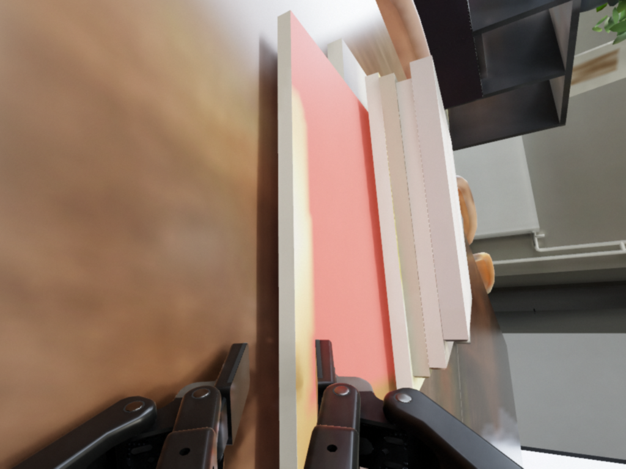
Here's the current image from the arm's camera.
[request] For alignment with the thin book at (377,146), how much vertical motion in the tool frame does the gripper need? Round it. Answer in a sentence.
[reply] That's 11 centimeters up, gripper frame.
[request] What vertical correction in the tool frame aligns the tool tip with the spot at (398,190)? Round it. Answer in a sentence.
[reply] Move 8 centimeters up.
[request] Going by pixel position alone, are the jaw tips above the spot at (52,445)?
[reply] Yes.
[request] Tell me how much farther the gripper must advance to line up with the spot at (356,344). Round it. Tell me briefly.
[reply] 6 centimeters or so.
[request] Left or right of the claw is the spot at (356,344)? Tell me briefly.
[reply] Hmm, right.
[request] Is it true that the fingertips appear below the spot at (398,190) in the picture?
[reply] Yes.
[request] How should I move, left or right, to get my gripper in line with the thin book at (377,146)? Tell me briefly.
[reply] Hmm, right.
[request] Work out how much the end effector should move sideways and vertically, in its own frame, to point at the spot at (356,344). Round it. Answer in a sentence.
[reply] To center the spot at (356,344) on the tool axis, the gripper moves 4 centimeters to the right and 2 centimeters down.
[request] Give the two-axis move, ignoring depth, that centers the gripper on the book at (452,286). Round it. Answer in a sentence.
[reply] You'd go 12 centimeters to the right and 1 centimeter up.
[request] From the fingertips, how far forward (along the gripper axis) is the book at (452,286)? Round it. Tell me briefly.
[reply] 10 centimeters in the pointing direction.
